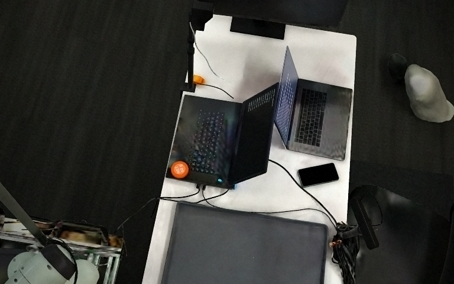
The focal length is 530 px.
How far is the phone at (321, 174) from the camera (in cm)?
232.9
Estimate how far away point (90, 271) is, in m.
1.632
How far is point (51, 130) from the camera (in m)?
3.076
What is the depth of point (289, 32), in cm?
253.9
